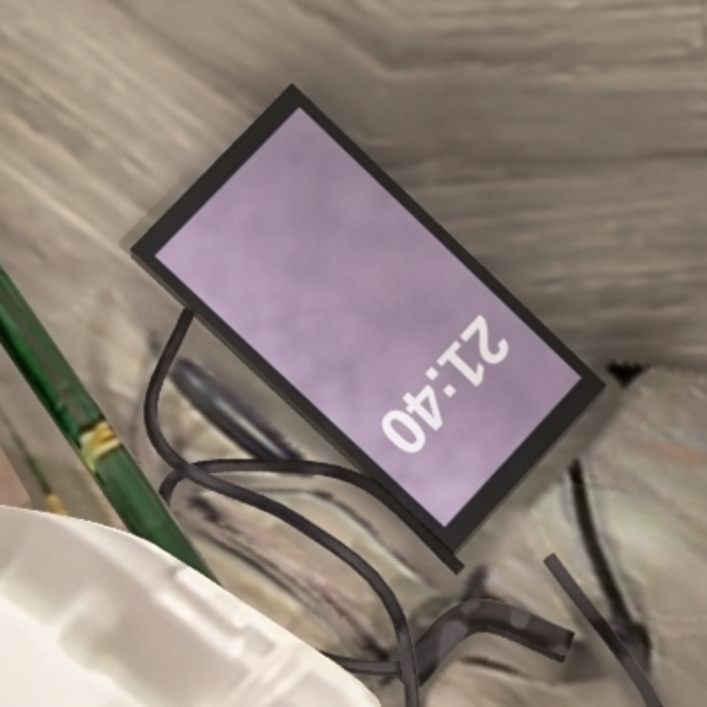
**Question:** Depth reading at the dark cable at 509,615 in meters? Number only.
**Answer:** 1.60

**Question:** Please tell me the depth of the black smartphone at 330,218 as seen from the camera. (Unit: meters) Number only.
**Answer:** 1.64

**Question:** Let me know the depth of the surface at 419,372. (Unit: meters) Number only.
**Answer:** 1.62

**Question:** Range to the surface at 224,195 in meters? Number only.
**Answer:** 1.64

